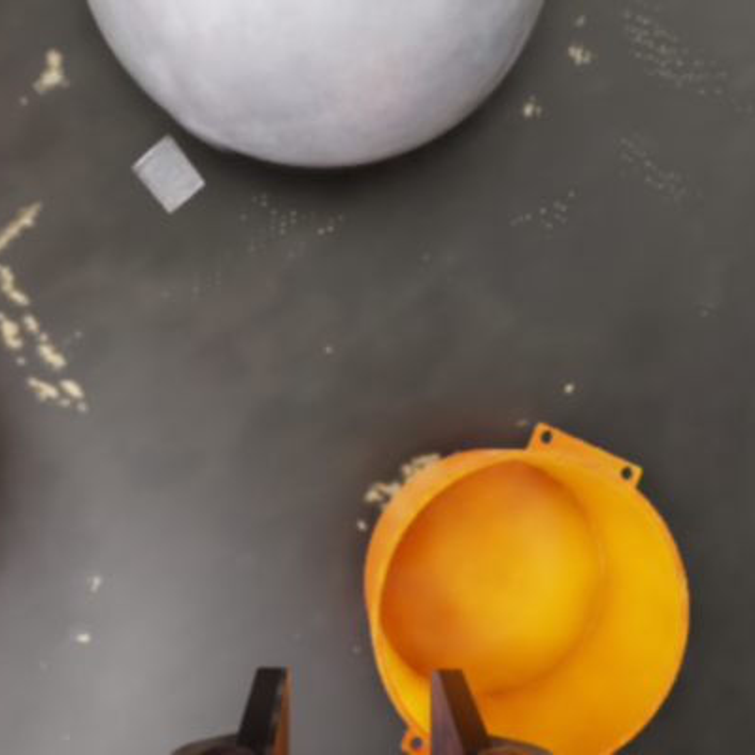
gripper approach distance the spot at (104, 206) (millimeters) = 69
three-part TCP move to the spot at (495, 125) (millimeters) = right by 46, up by 154 and forward by 81
L/R of the spot at (104, 206) w.r.t. gripper = left
